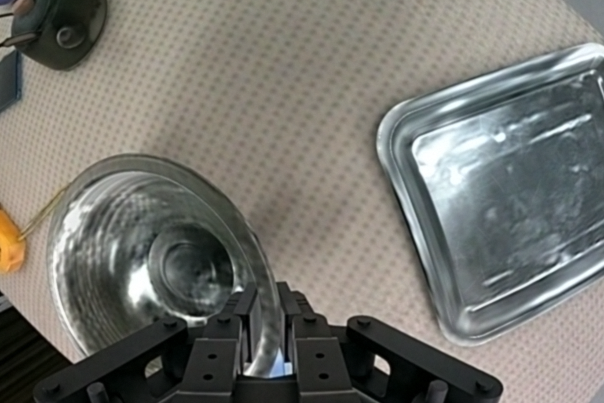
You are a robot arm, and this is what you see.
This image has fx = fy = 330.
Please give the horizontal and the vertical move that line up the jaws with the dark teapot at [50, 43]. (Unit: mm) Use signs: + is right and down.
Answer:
(-199, -187)
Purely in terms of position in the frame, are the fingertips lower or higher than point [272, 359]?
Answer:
higher
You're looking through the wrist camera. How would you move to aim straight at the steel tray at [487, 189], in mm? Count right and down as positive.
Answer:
(166, -51)
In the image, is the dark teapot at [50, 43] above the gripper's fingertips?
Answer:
yes
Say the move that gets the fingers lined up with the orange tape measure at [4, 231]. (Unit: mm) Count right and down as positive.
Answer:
(-327, -3)
